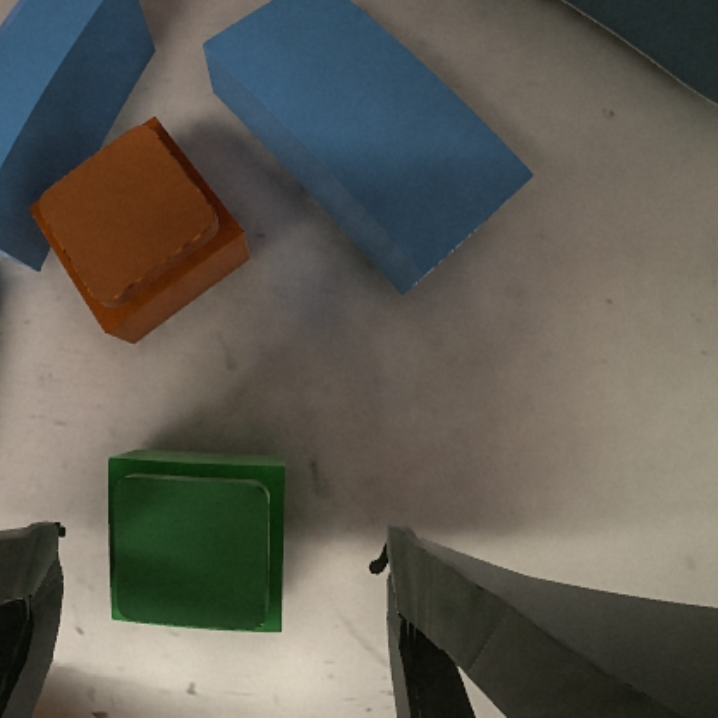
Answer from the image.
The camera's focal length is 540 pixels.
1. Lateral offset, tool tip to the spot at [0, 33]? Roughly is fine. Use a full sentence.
The left/right gap between the gripper fingers and the spot at [0, 33] measures 0.05 m left.
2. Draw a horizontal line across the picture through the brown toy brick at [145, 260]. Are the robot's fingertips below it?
Yes.
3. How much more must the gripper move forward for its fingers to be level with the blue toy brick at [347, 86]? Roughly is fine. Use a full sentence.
The blue toy brick at [347, 86] lies ahead of the gripper tips, along the gripper axis, by 0.03 m.
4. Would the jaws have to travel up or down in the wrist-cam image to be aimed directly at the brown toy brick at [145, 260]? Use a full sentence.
Pointing the TCP at the brown toy brick at [145, 260] means moving it in the image up.
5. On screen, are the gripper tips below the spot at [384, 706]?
No.
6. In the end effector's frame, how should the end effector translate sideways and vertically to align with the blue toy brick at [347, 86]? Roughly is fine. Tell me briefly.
Move the gripper 0.02 m right and 0.08 m up.
